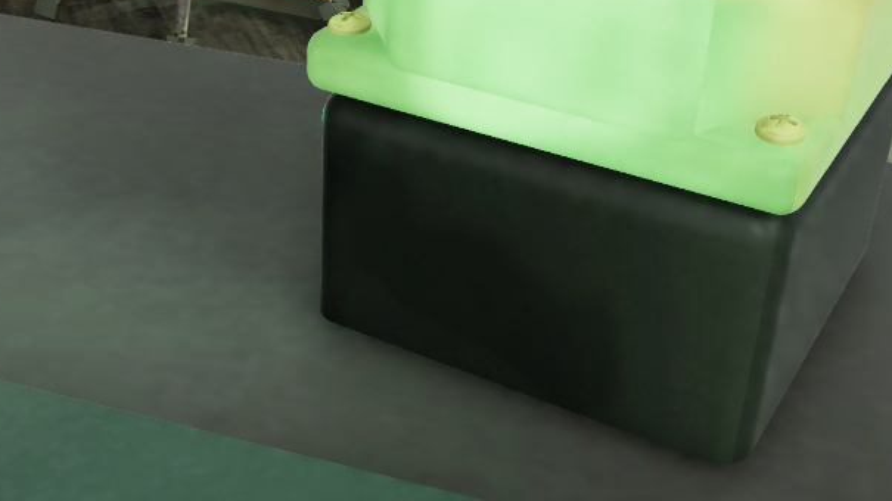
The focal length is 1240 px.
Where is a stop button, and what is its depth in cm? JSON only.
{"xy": [637, 223], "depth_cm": 16.8}
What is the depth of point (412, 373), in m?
0.194
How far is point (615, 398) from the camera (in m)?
0.181
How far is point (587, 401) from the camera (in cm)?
18.4
